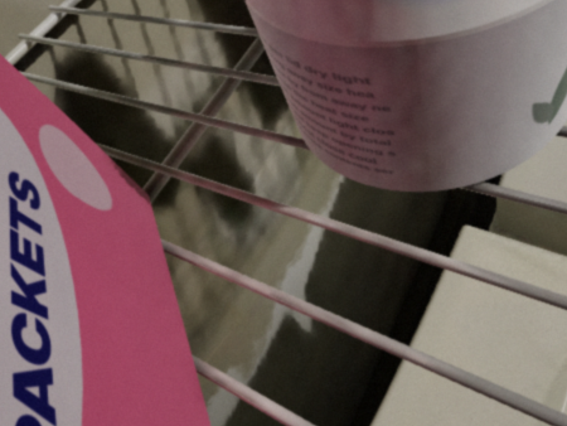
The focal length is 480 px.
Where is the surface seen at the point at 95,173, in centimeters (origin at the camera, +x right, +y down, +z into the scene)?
(-5.1, -1.1, 13.3)

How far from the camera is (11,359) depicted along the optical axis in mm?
71

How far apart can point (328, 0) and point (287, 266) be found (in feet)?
1.87

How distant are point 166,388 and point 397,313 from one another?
1.14 m

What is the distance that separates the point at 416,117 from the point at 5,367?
8.8 cm

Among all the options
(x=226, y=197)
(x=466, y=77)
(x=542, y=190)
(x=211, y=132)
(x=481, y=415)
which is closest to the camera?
(x=466, y=77)

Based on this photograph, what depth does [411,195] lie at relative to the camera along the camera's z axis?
3.357 feet

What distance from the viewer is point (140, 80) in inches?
14.68

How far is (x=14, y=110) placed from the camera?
0.362 ft

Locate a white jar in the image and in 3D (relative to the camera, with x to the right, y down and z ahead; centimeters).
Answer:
(398, 73), at (2.4, -2.9, 9.6)

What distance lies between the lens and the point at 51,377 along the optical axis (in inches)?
3.00

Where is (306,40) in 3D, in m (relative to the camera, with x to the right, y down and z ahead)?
(0.005, -0.037, 0.100)

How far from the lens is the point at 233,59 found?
0.45 m

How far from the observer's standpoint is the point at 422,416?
12.52 inches

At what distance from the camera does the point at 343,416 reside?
103.3 centimetres

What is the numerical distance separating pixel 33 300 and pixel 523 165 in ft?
1.23

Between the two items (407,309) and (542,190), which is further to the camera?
(407,309)

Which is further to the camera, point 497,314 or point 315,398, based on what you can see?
point 315,398
